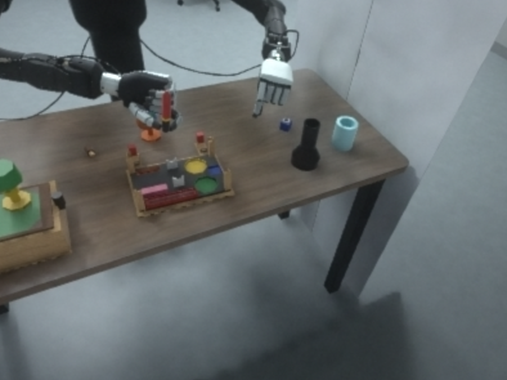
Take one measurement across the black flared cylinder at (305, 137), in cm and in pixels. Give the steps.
Physical size ≈ 13.7 cm
Edge pixels: (305, 119), (305, 171)
Apparent size = 171 − 119 = 52 px
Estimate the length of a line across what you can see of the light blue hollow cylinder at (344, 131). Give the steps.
Physical size ≈ 9.9 cm
Edge pixels: (339, 150), (349, 117)
Apparent size = √((349 − 339)² + (150 − 117)²) = 34 px
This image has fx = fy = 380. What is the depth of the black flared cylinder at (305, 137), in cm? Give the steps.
Depth = focal length × physical size ÷ apparent size = 380 × 13.7 ÷ 52 = 100.1 cm
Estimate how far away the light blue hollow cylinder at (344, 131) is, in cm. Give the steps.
Depth = focal length × physical size ÷ apparent size = 380 × 9.9 ÷ 34 = 110.6 cm
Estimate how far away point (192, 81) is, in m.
2.704
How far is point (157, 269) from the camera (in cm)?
164.3
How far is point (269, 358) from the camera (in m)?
1.428
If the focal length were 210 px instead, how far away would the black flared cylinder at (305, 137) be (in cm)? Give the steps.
Depth = focal length × physical size ÷ apparent size = 210 × 13.7 ÷ 52 = 55.3 cm
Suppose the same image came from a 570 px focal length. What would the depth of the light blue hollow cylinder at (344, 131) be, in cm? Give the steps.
Depth = focal length × physical size ÷ apparent size = 570 × 9.9 ÷ 34 = 166.0 cm
